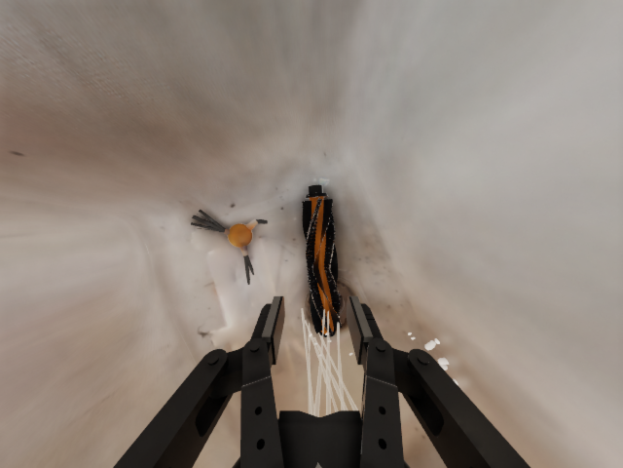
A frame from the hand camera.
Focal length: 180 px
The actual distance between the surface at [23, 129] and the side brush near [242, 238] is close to 15.1 cm.
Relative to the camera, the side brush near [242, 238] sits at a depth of 21.7 cm.
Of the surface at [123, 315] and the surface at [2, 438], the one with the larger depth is the surface at [123, 315].
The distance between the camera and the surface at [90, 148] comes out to 10.9 cm.
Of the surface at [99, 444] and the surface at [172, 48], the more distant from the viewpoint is the surface at [99, 444].
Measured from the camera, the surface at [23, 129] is 8.8 cm away.
